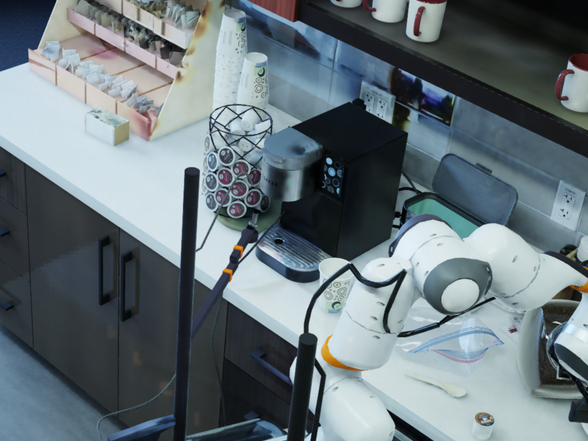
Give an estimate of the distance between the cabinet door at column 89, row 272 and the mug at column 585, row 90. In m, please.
1.56 m.

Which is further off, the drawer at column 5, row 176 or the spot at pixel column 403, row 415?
The drawer at column 5, row 176.

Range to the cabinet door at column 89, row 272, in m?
3.29 m.

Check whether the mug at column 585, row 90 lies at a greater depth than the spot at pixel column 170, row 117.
No.

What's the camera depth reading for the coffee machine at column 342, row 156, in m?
2.78 m.

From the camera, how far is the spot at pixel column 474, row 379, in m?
2.65 m.

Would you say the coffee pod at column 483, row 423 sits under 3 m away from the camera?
Yes.

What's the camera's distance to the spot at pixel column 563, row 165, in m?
2.79 m.

